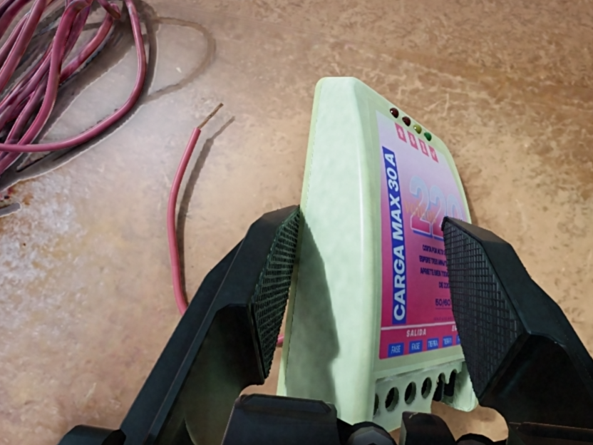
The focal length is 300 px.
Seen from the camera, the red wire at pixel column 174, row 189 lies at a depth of 6 inches.
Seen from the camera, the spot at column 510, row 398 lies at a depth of 2 inches.
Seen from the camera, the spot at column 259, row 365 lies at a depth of 3 inches.
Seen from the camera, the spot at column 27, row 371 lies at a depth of 6 inches.
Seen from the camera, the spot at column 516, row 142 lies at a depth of 6 inches.
